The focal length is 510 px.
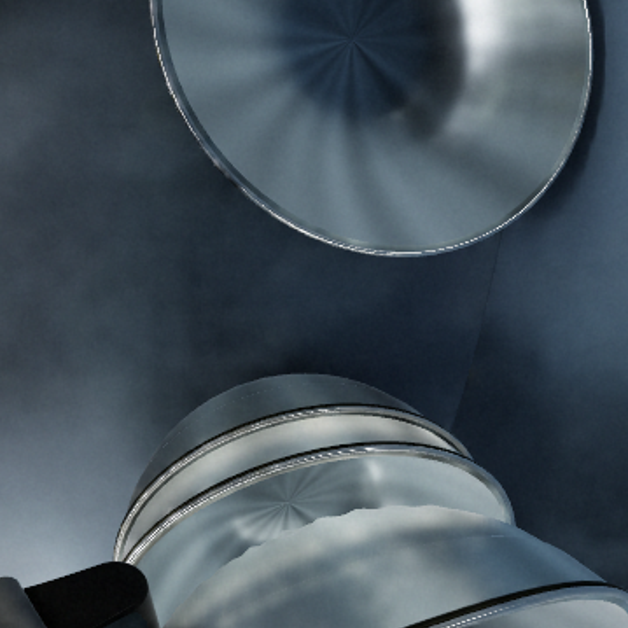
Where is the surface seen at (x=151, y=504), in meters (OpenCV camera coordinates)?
(-0.048, 0.060, 0.146)

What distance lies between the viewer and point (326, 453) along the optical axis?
0.432ft

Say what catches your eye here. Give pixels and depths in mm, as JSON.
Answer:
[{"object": "wide upright steel bowl", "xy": [443, 70], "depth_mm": 194}]

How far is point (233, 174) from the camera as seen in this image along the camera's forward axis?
0.451 feet

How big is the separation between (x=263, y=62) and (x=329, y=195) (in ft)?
0.193

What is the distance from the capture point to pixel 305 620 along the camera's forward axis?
3.30 inches

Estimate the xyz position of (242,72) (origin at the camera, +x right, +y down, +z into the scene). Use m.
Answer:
(-0.024, -0.085, 0.167)

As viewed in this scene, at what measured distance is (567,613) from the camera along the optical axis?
4.89 inches

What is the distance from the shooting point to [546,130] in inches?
6.74

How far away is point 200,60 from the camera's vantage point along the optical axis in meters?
0.143

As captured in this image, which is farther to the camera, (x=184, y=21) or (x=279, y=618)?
(x=184, y=21)

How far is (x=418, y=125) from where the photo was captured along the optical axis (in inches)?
7.74

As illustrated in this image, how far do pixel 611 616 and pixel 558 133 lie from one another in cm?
15.7

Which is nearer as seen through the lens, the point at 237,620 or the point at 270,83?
the point at 237,620

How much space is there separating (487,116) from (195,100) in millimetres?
119

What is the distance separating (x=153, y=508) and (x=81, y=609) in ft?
0.181

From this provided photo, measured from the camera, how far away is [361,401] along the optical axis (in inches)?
6.52

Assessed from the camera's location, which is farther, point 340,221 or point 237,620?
point 340,221
